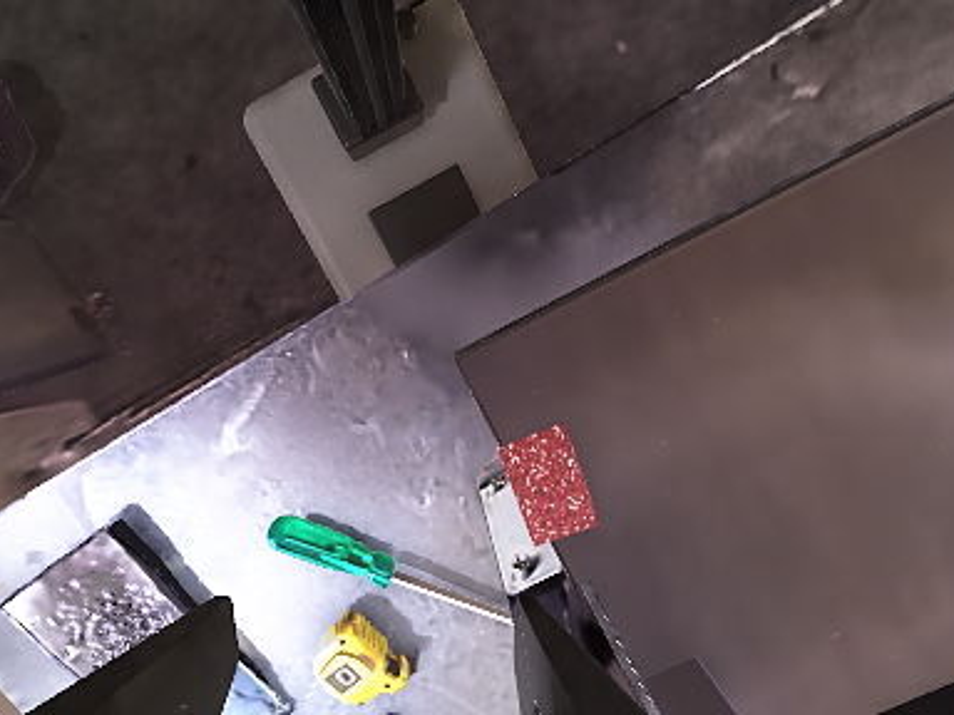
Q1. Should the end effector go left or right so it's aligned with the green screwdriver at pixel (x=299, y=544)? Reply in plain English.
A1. Left.

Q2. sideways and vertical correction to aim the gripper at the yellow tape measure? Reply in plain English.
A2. The move is 35 millimeters to the left and 222 millimeters down.

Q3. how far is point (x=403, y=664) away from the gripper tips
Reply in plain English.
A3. 310 millimeters from the fingertips.

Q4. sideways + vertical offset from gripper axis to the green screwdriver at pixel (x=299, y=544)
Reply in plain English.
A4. To center the green screwdriver at pixel (x=299, y=544) on the tool axis, the gripper moves 81 millimeters to the left and 128 millimeters down.

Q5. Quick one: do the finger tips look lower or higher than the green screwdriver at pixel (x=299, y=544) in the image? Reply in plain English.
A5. In the image, the finger tips appear lower than the green screwdriver at pixel (x=299, y=544).

